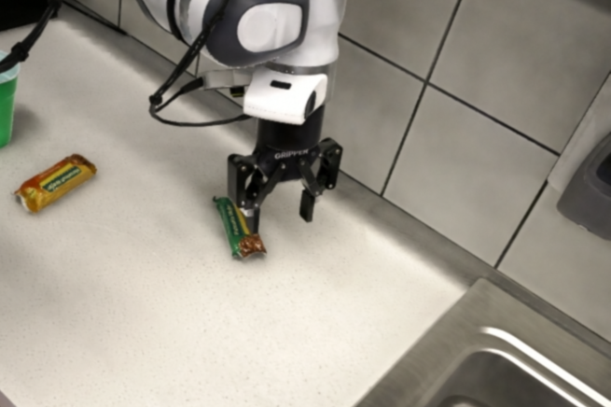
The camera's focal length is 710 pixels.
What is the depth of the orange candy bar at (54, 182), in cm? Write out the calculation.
Actual span ≈ 4.2 cm
Edge pixels: (47, 169), (62, 195)
Span in pixels = sqrt((62 - 47)^2 + (195 - 169)^2) = 30 px
Depth = focal length * actual span / span in pixels = 710 * 4.2 / 30 = 99.4 cm
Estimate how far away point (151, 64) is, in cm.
125.7
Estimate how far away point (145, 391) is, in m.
0.763
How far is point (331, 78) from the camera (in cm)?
75.1
